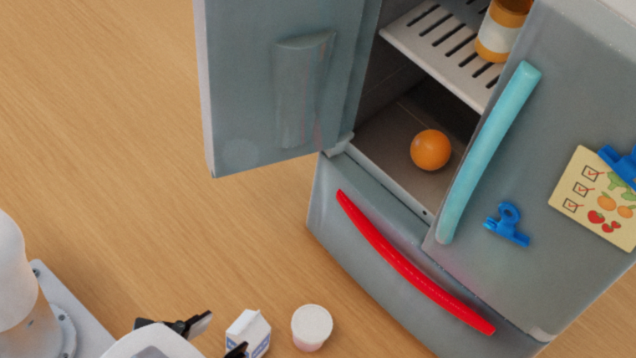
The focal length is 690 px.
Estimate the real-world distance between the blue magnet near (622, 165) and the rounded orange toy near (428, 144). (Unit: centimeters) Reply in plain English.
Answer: 31.8 cm or so.
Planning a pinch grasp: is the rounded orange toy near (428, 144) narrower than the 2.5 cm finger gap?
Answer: Nope
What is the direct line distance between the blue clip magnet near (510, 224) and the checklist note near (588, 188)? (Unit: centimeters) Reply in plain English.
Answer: It comes to 11.0 cm.
